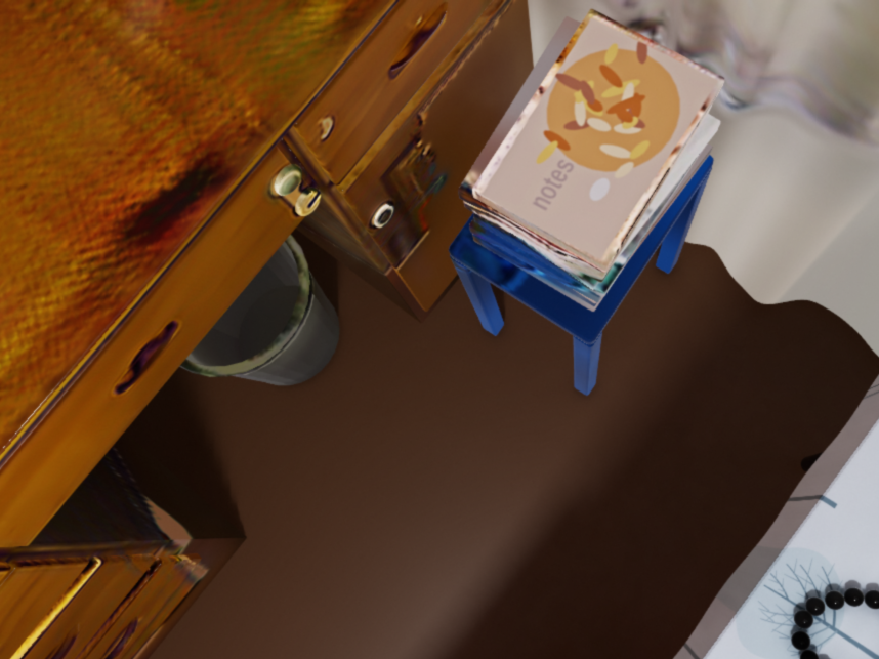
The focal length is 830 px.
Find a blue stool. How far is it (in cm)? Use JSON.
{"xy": [550, 301], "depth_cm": 106.1}
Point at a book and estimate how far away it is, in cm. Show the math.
Position in the image: (591, 127)
Edge pixels: (536, 234), (656, 43)
Size in pixels = sqrt((656 - 536)**2 + (234 - 43)**2) = 226 px
Physical size ~ 25.1 cm
Distance = focal length * physical size / size in pixels = 830 * 25.1 / 226 = 92.2 cm
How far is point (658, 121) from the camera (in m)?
0.894
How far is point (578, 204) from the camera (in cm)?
88.5
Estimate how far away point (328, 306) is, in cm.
145.5
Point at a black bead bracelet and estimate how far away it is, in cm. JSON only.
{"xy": [797, 641], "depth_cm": 68.0}
